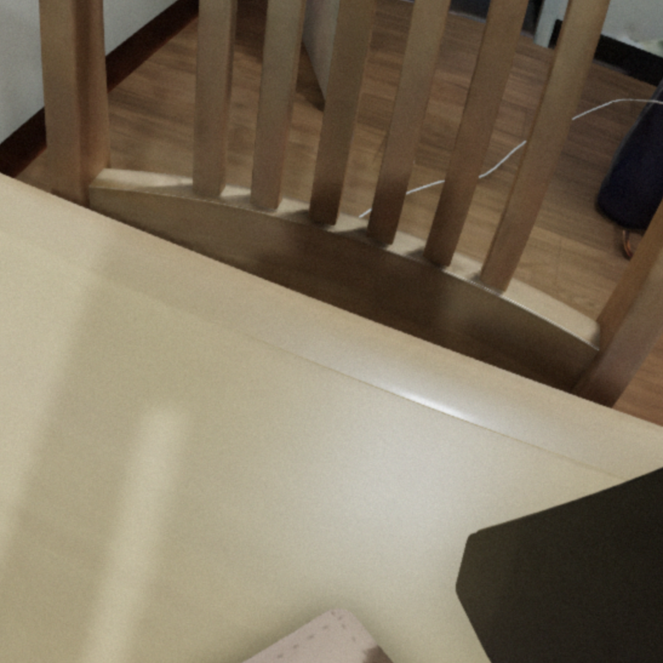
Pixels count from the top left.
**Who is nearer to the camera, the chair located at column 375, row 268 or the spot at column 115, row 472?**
spot at column 115, row 472

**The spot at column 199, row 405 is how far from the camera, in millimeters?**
139

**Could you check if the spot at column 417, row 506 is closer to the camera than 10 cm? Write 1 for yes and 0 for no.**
0

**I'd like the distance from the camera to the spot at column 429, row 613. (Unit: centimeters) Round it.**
12

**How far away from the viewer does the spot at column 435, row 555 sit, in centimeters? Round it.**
13

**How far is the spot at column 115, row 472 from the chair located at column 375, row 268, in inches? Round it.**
14

